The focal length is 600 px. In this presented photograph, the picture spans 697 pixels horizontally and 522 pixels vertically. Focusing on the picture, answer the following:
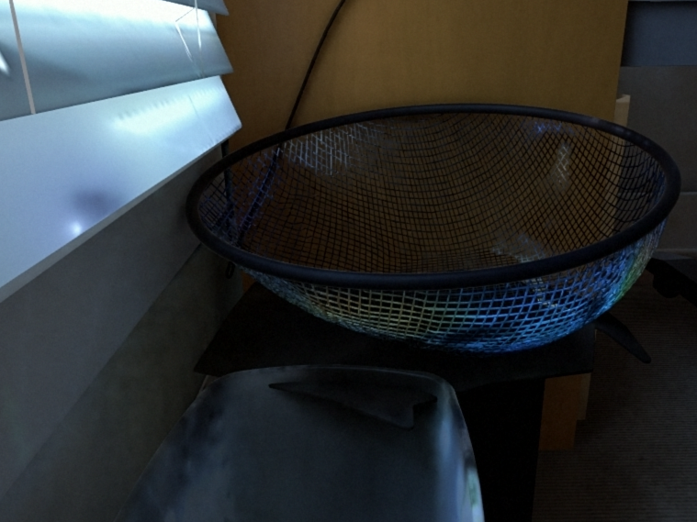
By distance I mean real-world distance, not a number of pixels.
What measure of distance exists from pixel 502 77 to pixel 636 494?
54.3cm

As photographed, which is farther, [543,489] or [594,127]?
[543,489]

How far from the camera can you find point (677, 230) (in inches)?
62.08

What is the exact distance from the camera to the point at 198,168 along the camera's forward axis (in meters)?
0.554

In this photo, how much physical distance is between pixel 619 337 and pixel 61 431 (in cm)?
46.2

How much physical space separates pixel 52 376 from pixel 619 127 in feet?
1.664

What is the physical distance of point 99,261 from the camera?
33.5 centimetres

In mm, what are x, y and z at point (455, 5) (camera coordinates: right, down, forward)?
(116, -275, 647)

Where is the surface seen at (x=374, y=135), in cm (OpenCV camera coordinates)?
(3.0, -14.5, 69.6)

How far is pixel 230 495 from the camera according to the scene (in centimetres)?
47.8

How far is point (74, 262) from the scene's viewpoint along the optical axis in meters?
0.306

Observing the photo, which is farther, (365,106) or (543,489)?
(543,489)

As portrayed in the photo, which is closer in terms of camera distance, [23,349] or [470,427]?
[23,349]

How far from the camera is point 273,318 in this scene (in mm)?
600

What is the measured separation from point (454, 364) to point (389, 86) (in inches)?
13.26

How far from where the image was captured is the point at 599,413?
91.1cm

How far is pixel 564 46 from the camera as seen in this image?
656mm

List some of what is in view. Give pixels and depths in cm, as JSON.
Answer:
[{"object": "mesh basket", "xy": [255, 266], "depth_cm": 40.6}]
